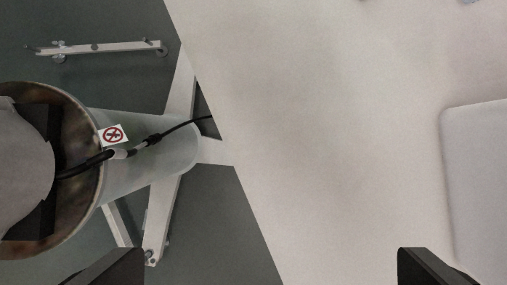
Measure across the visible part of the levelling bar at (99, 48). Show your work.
Physical size ≈ 43.3 cm
Endpoints: (35, 53), (163, 45)
Apparent size = √((163 − 35)² + (53 − 45)²) = 128 px
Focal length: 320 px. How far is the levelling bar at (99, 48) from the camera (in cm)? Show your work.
Distance from the camera = focal length × physical size ÷ apparent size = 320 × 43.3 ÷ 128 = 108.2 cm
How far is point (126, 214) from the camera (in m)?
1.14
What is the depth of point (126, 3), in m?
1.20
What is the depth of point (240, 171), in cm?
41.6
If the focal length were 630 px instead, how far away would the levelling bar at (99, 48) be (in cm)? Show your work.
Distance from the camera = focal length × physical size ÷ apparent size = 630 × 43.3 ÷ 128 = 213.1 cm
